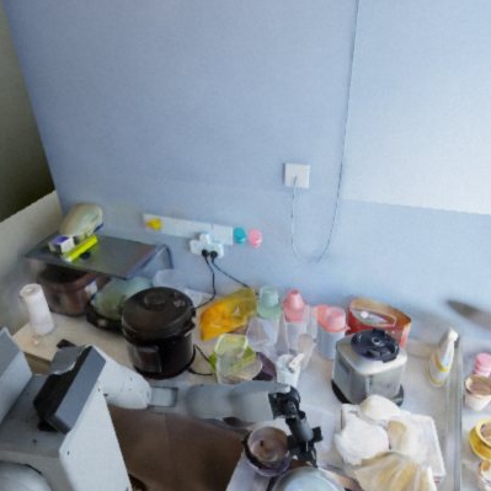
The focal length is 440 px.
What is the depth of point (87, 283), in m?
2.06
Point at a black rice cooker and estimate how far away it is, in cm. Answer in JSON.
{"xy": [181, 355], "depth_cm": 170.0}
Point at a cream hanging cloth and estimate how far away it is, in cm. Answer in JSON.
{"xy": [403, 489], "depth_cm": 115.6}
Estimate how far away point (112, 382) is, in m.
1.17
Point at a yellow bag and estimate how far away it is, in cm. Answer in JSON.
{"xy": [243, 303], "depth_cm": 189.6}
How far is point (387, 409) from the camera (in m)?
1.35
